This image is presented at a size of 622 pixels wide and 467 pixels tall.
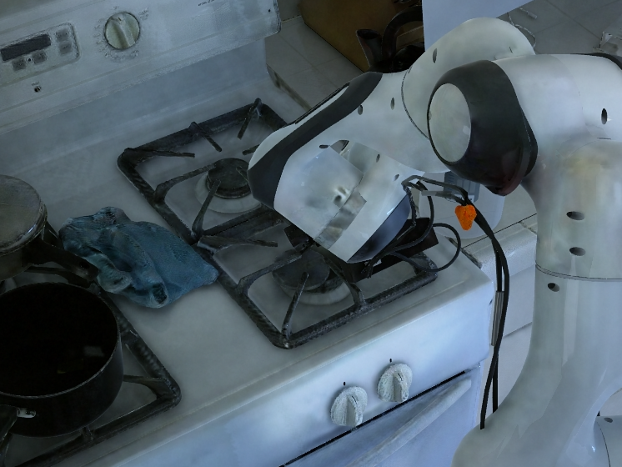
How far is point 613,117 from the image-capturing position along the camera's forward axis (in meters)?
1.190

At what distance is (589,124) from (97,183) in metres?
0.976

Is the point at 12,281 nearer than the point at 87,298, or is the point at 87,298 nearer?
the point at 87,298

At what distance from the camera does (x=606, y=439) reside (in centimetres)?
117.5

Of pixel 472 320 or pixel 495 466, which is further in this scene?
pixel 472 320

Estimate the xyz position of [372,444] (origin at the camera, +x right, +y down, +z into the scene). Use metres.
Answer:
(0.085, 0.292, 1.877)

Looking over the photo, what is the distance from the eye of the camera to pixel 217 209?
1987mm

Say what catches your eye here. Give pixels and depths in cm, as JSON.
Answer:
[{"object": "stove knob", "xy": [391, 389], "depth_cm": 179.3}, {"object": "burner grate", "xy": [229, 284], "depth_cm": 181.9}, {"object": "silver pot", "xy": [21, 255], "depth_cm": 177.0}, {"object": "blue cloth", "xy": [163, 274], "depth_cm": 180.9}, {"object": "stove grate", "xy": [126, 161], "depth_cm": 200.5}]

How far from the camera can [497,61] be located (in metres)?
1.187

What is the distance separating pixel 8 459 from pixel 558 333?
30.79 inches

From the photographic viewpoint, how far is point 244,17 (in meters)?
2.022

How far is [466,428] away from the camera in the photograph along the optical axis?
2005 millimetres

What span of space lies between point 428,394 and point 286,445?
0.813ft

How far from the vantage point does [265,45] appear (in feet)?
7.268

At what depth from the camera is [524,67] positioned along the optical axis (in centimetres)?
117.2

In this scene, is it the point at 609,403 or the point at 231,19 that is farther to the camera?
the point at 609,403

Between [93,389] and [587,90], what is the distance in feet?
2.282

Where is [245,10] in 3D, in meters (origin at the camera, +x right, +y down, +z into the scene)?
(-0.097, -0.331, 2.019)
